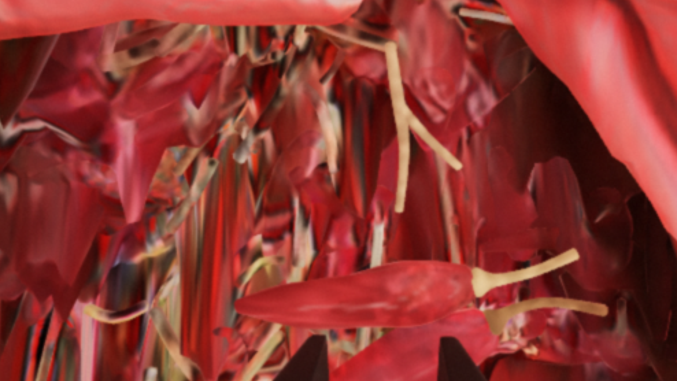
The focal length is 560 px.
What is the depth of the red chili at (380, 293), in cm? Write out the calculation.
Actual size ≈ 8.1 cm
Edges: (239, 297), (473, 292)
Size in pixels = √((473 − 239)² + (297 − 292)²) = 234 px
Distance from the camera = focal length × actual size ÷ size in pixels = 560 × 8.1 ÷ 234 = 19.4 cm
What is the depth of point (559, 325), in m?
0.253
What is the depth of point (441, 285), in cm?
19.3
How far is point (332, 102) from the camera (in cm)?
21.0
